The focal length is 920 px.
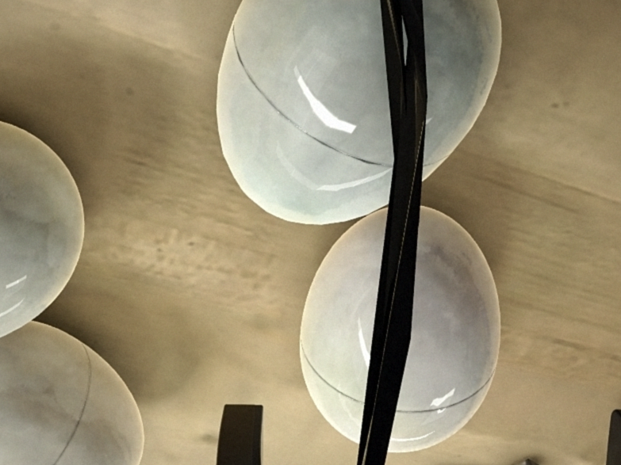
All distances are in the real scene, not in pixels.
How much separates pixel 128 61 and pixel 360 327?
7.2 centimetres

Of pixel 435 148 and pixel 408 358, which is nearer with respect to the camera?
pixel 435 148

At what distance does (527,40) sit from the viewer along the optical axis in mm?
186

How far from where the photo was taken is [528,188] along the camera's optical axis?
212 millimetres

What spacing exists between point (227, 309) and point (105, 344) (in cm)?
3.6

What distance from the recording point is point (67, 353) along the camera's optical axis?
220 mm

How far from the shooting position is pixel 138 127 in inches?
7.77

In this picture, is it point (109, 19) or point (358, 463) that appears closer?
point (358, 463)

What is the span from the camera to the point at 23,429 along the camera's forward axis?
8.12 inches

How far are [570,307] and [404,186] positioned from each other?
0.170 m

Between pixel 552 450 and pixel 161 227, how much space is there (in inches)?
5.72

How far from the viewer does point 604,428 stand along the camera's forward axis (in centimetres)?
27.6

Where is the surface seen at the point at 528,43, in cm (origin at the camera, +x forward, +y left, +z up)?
(18.6, -4.4, 3.8)

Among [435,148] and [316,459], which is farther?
[316,459]

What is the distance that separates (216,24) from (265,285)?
75 mm

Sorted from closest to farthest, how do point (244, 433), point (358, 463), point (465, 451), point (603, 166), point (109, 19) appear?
1. point (358, 463)
2. point (244, 433)
3. point (109, 19)
4. point (603, 166)
5. point (465, 451)

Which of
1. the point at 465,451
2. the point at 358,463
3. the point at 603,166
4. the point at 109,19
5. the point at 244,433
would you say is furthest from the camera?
the point at 465,451

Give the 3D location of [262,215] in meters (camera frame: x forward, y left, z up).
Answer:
(0.216, 0.011, 0.004)

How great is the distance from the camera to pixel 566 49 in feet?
0.614

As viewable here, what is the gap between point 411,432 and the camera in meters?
0.198

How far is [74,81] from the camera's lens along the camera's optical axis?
189 millimetres

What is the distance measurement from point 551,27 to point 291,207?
0.216ft

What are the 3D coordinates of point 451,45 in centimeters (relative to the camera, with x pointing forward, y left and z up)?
(14.0, -2.1, 2.8)
